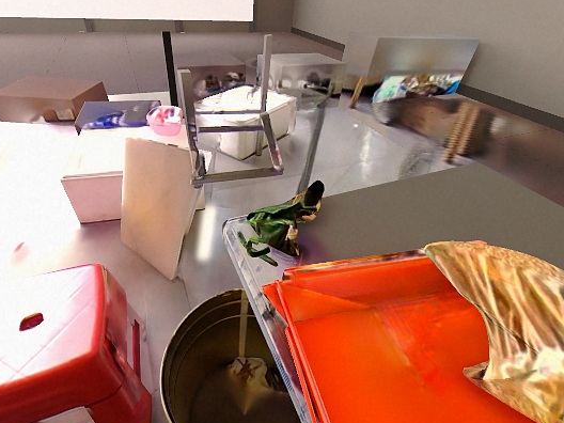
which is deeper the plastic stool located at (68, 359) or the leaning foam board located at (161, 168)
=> Of the pair the plastic stool located at (68, 359) and the leaning foam board located at (161, 168), the one farther out is the leaning foam board.
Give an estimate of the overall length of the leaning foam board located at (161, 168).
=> End to end, the leaning foam board located at (161, 168) spans about 17.5 in.
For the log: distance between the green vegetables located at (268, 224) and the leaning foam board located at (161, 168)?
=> distance from the green vegetables located at (268, 224) to the leaning foam board located at (161, 168) is roughly 25.9 in
